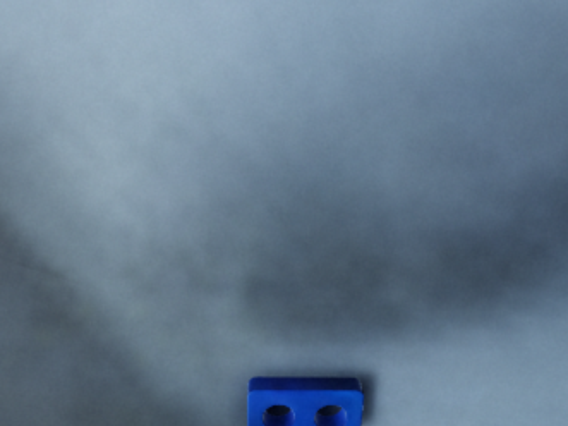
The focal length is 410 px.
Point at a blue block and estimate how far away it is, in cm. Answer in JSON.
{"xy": [306, 411], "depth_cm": 15.8}
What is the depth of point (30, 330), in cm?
15.7
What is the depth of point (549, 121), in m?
0.14
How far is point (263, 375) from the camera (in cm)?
16.3
